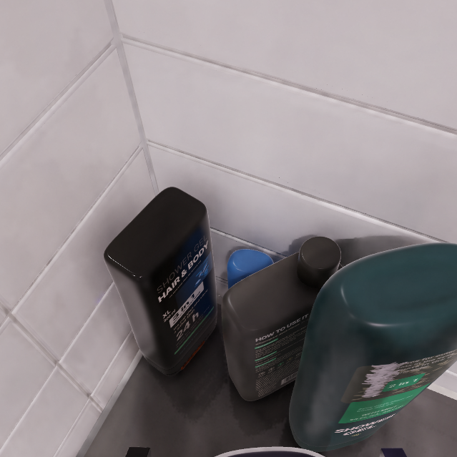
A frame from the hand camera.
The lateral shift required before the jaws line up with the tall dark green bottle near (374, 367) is 5.0 cm right.
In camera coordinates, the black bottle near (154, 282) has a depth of 28.8 cm.
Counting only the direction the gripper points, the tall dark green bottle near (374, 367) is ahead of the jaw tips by 4.4 cm.
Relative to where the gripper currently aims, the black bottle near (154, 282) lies 6.2 cm left and 3.0 cm up.
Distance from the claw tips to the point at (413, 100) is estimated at 15.7 cm.
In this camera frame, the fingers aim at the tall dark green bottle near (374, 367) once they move up.
